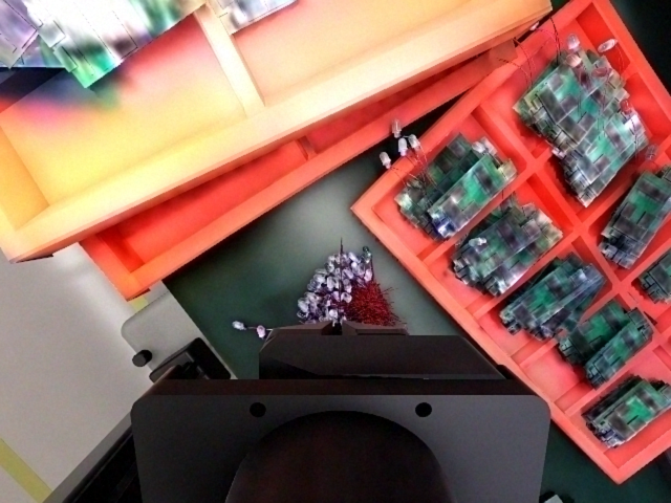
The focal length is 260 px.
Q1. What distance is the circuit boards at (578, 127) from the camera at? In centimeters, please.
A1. 23.3 cm

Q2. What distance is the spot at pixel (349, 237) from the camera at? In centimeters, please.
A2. 25.6 cm

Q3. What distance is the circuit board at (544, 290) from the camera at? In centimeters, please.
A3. 24.3 cm

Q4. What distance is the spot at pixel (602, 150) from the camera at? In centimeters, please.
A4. 24.5 cm

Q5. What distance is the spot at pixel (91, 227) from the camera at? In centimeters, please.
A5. 17.5 cm

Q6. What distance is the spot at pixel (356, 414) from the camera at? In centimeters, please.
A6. 6.2 cm

